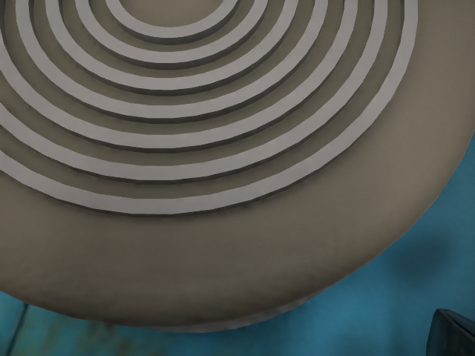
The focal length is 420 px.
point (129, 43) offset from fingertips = 0.5 inches left, 2.3 inches up, 0.4 inches forward
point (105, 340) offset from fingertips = 1.1 inches left, 0.6 inches down, 0.6 inches forward
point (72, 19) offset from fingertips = 0.9 inches left, 2.5 inches up, 0.6 inches forward
